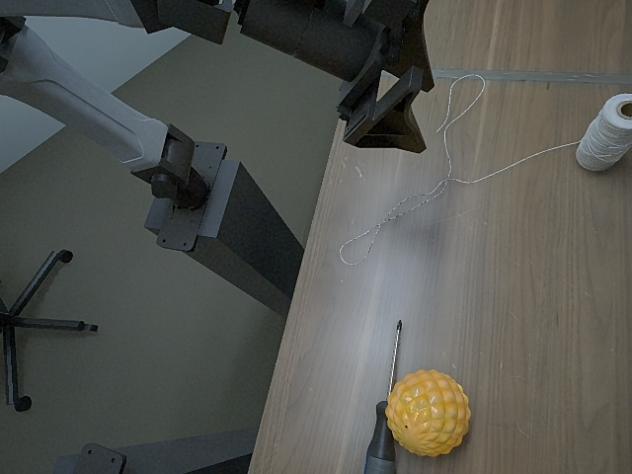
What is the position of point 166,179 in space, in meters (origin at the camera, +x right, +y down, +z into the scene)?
(-0.208, -0.080, 0.581)

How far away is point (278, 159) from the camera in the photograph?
5.735ft

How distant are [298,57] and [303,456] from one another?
1.502ft

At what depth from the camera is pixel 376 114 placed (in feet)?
1.181

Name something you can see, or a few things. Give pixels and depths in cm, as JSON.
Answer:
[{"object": "yellow ball", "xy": [434, 424], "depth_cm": 43.3}, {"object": "white spool", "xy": [622, 124], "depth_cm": 48.9}]

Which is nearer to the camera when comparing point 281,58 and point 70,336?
point 70,336

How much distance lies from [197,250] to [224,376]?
32.86 inches

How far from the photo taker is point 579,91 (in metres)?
0.623

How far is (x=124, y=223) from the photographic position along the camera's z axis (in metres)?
1.803

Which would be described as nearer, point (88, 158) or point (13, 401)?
point (13, 401)

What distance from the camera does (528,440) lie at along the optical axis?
485 millimetres

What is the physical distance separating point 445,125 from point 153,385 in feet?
4.484

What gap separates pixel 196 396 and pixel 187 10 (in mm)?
1406

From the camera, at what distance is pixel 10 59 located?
16.00 inches

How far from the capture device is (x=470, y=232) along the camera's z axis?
1.915 feet

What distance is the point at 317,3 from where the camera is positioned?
342 millimetres

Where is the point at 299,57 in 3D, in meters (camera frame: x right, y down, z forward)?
(-0.014, -0.152, 0.358)

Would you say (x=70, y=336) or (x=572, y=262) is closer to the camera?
(x=572, y=262)
